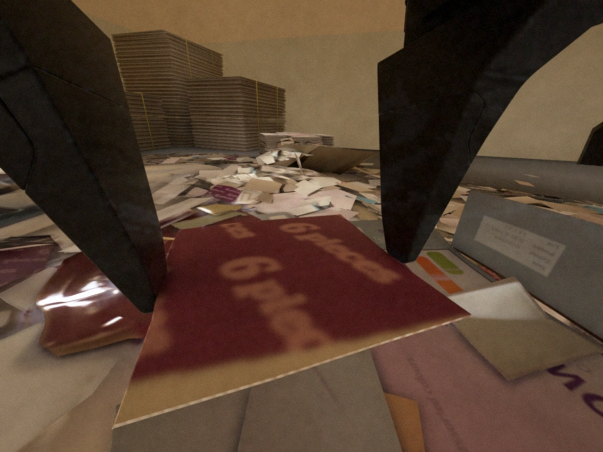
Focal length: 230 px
The scene depth at the scrap at pixel (217, 208) is 52.1 centimeters.
Of the surface at (476, 335) and the surface at (203, 430), the one nearer the lens is the surface at (203, 430).
Seen from the camera, the surface at (595, 287) lies at a depth of 18.1 centimeters.
